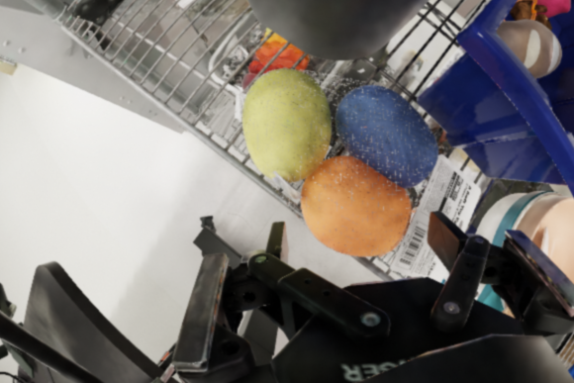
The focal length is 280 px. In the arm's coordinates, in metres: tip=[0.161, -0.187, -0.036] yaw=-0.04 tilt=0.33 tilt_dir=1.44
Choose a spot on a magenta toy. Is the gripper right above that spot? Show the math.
Magenta toy: pixel (551, 10)
Going straight down, the gripper lands at: (355, 221)
Gap right in the image ≈ 0.273 m
Gap up in the image ≈ 0.229 m
Image right, in the arm's axes = (cos(yaw), sin(yaw)) = (cos(-0.04), sin(-0.04)) = (0.999, -0.040)
Image up, in the arm's axes = (-sin(yaw), cos(yaw)) = (0.040, 0.999)
Move = gap right × image right + gap up × image up = 0.273 × (0.999, -0.040) + 0.229 × (0.040, 0.999) = (0.282, 0.218) m
New position = tip + move = (0.161, -0.187) + (0.282, 0.218) = (0.443, 0.031) m
Length of the move = √(0.282² + 0.218²) = 0.356 m
Lined up (within 0.02 m)? 0.356 ≥ 0.02, so no
